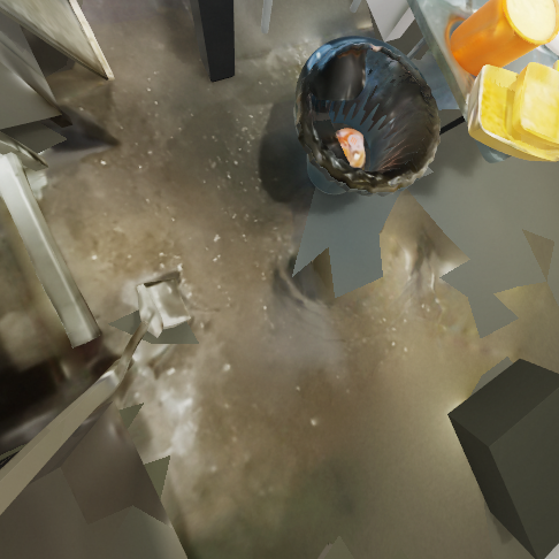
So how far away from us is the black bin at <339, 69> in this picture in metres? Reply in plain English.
Along the camera's viewing axis, the black bin at <339, 69> is 0.818 metres out.
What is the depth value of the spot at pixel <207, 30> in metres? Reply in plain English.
Seen from the camera, the spot at pixel <207, 30> lies at a depth of 0.908 metres.
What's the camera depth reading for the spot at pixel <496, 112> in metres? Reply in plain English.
From the viewpoint of this photo, the spot at pixel <496, 112> is 0.693 metres away.
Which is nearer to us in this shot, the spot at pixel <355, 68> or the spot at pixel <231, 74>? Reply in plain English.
From the camera's viewpoint, the closer of the spot at pixel <355, 68> and the spot at pixel <231, 74> is the spot at pixel <355, 68>.
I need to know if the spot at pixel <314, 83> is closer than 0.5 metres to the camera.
No.
